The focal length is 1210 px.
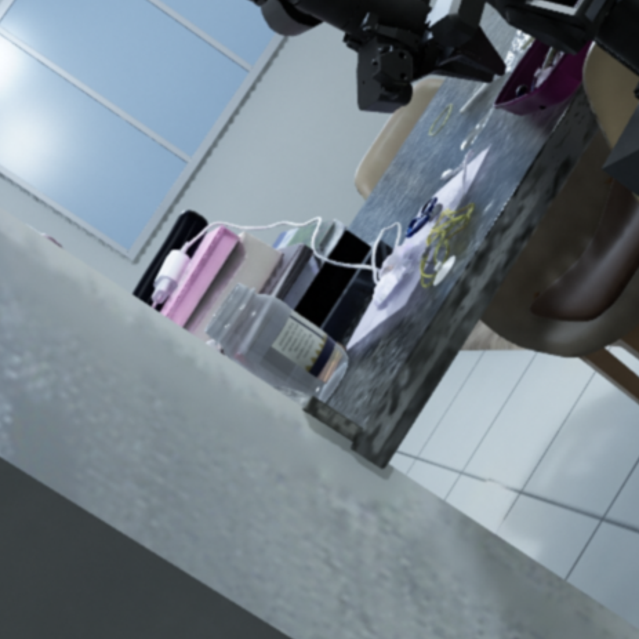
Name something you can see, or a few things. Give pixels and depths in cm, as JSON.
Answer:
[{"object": "pink book", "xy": [210, 254], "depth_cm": 132.7}, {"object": "white charger", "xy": [178, 264], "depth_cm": 141.9}]

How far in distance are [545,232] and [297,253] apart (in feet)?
2.694

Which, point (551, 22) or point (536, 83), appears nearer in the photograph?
point (551, 22)

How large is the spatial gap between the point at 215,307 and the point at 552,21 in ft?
2.084

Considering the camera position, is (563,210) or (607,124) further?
(563,210)

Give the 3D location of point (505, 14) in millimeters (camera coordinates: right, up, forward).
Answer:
(125, 205, 814)

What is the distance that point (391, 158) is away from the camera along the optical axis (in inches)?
79.96

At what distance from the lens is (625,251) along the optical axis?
169.1 cm

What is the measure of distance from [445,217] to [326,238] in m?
0.163

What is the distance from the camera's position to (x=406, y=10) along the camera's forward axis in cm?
105.7

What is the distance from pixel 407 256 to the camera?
4.106 feet

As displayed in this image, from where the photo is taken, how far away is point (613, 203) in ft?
6.248

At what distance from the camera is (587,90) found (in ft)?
3.305

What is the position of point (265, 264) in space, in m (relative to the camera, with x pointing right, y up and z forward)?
(-0.060, 0.061, 1.345)

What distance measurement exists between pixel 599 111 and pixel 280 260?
18.16 inches

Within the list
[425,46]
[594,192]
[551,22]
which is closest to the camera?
[551,22]

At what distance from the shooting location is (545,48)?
1209mm

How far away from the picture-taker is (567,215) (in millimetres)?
2016
